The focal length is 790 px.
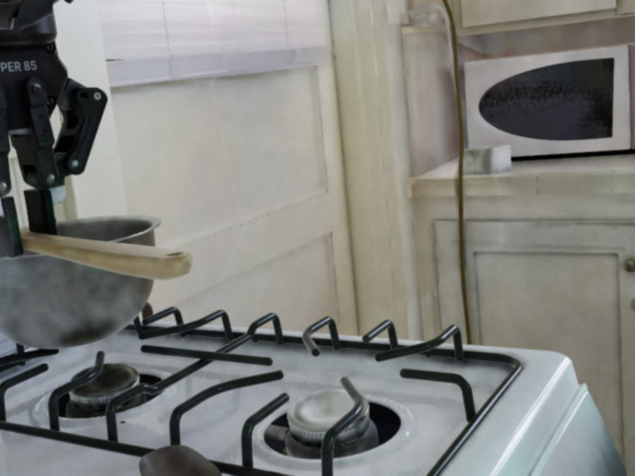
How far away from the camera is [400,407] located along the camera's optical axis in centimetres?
60.0

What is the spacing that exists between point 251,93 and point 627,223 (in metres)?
0.820

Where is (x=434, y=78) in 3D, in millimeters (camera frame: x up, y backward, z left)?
(400, -1983, -294)

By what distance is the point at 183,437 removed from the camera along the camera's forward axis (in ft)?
1.961

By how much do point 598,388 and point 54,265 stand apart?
4.758 feet

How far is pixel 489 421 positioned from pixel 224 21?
1.072 m

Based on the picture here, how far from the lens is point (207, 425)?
61.5 cm

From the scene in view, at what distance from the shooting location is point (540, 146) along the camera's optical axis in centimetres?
190.9

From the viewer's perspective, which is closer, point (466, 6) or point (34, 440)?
point (34, 440)

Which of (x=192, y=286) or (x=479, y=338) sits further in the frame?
(x=479, y=338)

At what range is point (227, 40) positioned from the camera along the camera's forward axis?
142.5 cm

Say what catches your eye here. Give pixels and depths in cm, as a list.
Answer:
- microwave (498, 95): 191.0 cm
- wooden spoon (150, 265): 39.9 cm
- small white box (479, 155): 180.2 cm
- stove grate (244, 337): 67.6 cm

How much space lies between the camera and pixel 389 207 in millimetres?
1830

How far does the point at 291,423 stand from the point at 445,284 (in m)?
1.343

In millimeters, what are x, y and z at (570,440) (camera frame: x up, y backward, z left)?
(-141, -551, -177)

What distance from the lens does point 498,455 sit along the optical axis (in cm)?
47.0

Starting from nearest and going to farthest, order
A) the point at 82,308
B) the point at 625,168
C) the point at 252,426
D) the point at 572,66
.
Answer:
the point at 252,426 → the point at 82,308 → the point at 625,168 → the point at 572,66

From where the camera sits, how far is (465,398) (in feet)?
1.708
